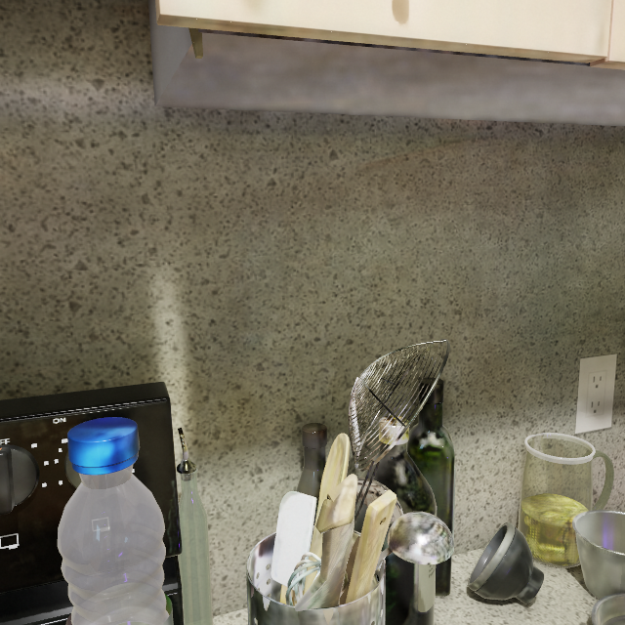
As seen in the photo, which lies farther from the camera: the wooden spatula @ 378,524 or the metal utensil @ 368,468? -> the metal utensil
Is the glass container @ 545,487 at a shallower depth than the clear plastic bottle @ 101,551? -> nope
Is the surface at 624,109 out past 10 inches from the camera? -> yep
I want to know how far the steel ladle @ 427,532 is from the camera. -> 19.1 inches
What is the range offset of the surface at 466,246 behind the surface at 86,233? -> 6.2 inches
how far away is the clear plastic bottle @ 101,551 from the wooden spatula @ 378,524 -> 7.5 inches
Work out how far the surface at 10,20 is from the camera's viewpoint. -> 20.8 inches
